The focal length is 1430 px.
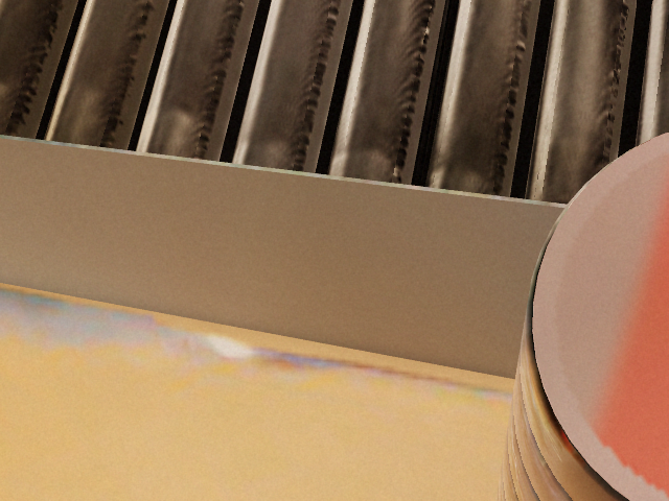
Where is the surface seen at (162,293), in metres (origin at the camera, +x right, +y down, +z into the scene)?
(-0.045, 0.011, 0.375)

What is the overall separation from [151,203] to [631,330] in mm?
149

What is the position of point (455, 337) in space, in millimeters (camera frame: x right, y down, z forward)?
(30, 22, 357)

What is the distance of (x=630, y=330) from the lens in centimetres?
20.0

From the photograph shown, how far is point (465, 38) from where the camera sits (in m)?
0.357

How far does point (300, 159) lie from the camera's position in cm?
34.7

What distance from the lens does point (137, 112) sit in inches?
14.38

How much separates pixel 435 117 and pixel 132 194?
0.093 meters

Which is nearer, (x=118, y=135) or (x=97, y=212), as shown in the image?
(x=97, y=212)

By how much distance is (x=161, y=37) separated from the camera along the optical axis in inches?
15.11

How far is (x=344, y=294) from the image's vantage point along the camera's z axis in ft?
1.139

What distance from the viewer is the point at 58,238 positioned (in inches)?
13.96

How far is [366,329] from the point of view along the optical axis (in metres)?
0.366

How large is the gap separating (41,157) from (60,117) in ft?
0.147

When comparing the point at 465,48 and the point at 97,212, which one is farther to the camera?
the point at 465,48

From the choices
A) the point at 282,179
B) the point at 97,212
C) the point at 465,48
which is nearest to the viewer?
the point at 282,179

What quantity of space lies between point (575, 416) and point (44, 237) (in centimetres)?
19.4

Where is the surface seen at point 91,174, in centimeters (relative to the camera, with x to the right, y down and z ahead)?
(-5.3, -1.7, 31.4)

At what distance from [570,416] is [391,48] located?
0.579 feet

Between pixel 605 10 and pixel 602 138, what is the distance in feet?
0.116

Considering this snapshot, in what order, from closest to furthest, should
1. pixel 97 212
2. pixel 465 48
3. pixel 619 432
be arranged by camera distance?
pixel 619 432, pixel 97 212, pixel 465 48

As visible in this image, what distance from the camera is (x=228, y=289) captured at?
362 millimetres

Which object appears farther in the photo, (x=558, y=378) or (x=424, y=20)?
(x=424, y=20)
